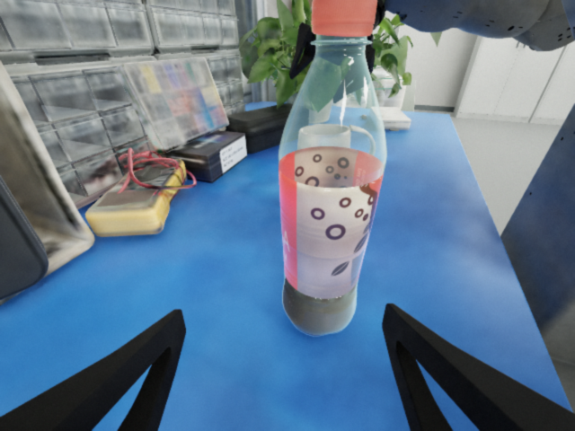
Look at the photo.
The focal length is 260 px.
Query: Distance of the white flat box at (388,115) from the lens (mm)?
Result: 772 millimetres
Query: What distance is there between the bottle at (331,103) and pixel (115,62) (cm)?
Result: 42.8 centimetres
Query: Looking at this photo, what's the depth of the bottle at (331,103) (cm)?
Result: 12.4 centimetres
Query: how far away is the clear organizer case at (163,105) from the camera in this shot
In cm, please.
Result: 43.0 centimetres
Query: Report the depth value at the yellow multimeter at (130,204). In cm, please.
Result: 32.7 centimetres
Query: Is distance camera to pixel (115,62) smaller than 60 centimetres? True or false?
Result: true
